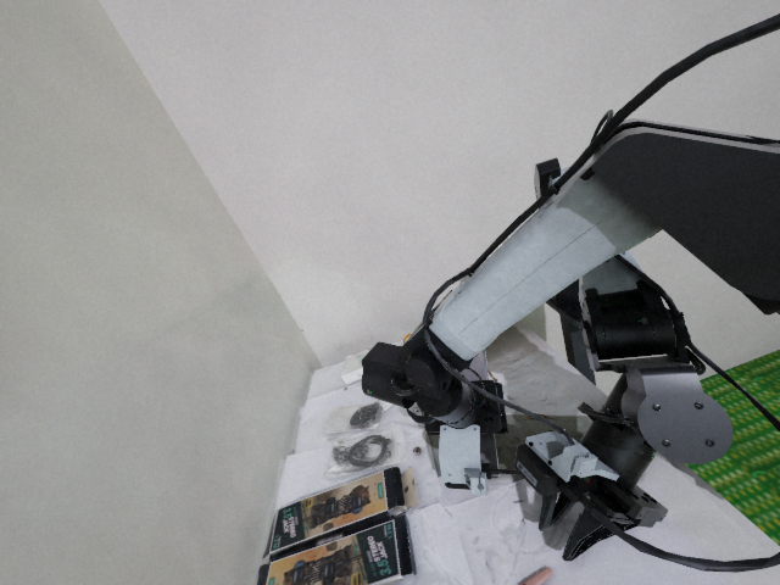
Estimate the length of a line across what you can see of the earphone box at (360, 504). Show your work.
True span ≈ 23.1 cm
Edge pixels: (268, 537), (415, 485)
Span in pixels = √((415 − 268)² + (537 − 485)²) = 156 px
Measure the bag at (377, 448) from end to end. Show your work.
True span ≈ 13.8 cm
Edge pixels: (330, 459), (404, 442)
Span in pixels = √((404 − 330)² + (459 − 442)²) = 76 px
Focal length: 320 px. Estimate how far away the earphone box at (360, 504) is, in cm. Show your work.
Depth = focal length × true span ÷ span in pixels = 320 × 23.1 ÷ 156 = 47.4 cm
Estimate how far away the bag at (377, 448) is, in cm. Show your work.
Depth = focal length × true span ÷ span in pixels = 320 × 13.8 ÷ 76 = 58.1 cm
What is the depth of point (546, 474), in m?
0.293
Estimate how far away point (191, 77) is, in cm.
76.1
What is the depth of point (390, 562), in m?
0.398
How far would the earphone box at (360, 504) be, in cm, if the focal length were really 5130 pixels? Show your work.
Depth = focal length × true span ÷ span in pixels = 5130 × 23.1 ÷ 156 = 759.6 cm
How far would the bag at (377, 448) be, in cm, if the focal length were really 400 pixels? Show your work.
Depth = focal length × true span ÷ span in pixels = 400 × 13.8 ÷ 76 = 72.6 cm
